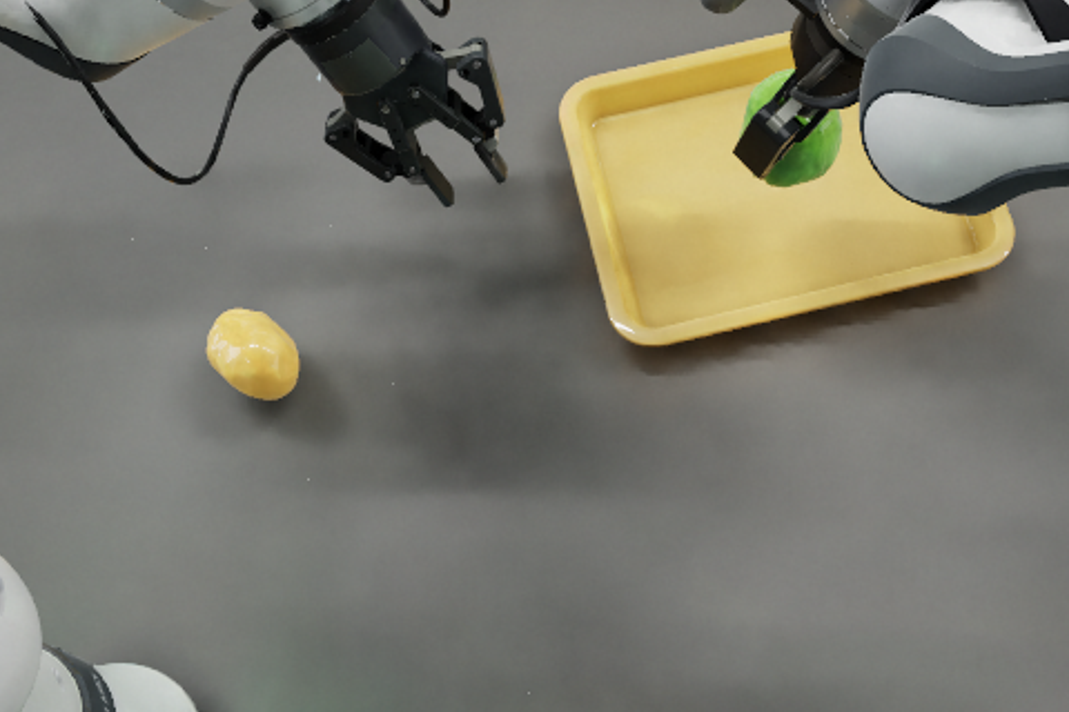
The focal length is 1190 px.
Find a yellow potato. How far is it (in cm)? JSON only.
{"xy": [252, 341], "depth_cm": 89.4}
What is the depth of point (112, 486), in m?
0.946
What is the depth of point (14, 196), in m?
1.045
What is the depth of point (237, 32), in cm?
109.5
